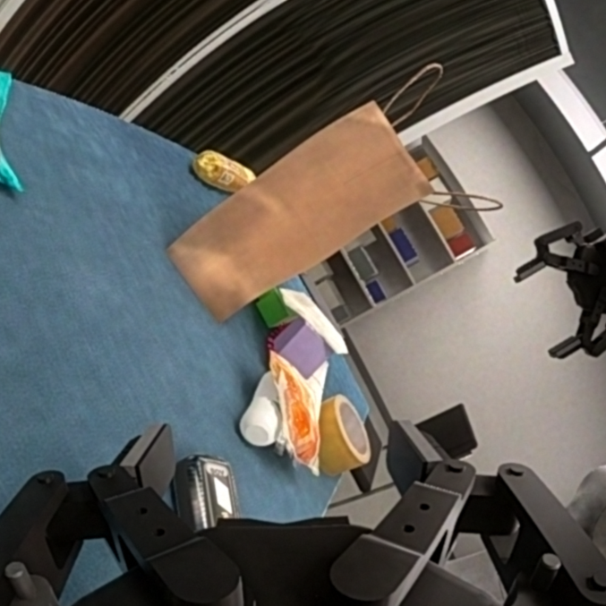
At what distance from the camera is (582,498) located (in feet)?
1.213

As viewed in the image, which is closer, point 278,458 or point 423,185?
point 423,185

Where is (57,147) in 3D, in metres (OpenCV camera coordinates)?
(-0.241, -0.170, 0.308)

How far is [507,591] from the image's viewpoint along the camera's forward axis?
2.67 inches

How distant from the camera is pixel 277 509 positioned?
0.316 metres

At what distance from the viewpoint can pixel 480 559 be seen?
0.376 meters

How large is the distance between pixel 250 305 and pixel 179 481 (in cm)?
30.9

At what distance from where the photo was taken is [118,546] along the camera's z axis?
0.068 metres

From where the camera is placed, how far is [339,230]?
0.358 metres

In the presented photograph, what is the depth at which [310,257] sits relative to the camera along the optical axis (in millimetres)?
369

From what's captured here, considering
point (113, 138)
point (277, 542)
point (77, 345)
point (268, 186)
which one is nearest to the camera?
point (277, 542)

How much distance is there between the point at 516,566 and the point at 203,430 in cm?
26.8

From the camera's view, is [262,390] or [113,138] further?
[113,138]

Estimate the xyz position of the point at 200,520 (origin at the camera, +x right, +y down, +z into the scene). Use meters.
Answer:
(-0.063, 0.136, 0.204)

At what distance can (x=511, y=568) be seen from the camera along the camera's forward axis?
7.0 cm

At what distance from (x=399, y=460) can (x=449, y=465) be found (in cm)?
3.2

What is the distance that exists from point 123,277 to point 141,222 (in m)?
0.099

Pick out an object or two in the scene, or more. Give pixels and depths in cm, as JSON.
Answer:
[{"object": "paper bag", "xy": [257, 243], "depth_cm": 37.8}]
